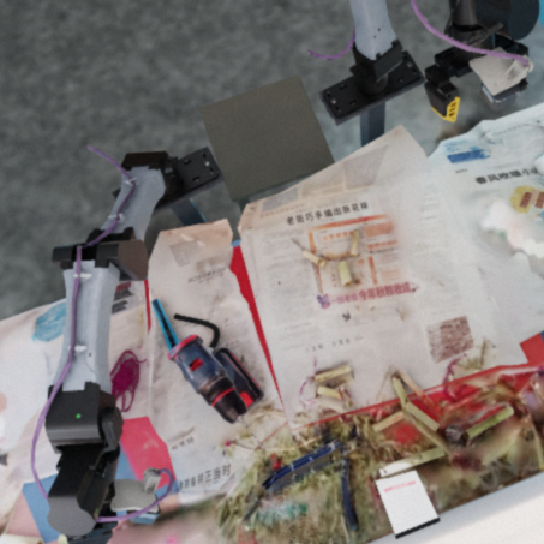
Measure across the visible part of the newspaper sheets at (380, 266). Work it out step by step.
Physical span: about 41.9 cm
Opposite edges: (256, 302), (465, 243)
Span in pixels = sqrt((465 - 256)^2 + (302 - 243)^2) = 217 px
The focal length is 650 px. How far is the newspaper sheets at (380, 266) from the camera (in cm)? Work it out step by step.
Distance = focal length * physical span / span in pixels = 650 * 41.9 / 217 = 125.5 cm
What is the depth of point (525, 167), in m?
1.305
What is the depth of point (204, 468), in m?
1.158
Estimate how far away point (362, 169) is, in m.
1.330
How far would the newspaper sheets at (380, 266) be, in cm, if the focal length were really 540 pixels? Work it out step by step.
Distance = focal length * physical span / span in pixels = 540 * 41.9 / 217 = 104.3 cm
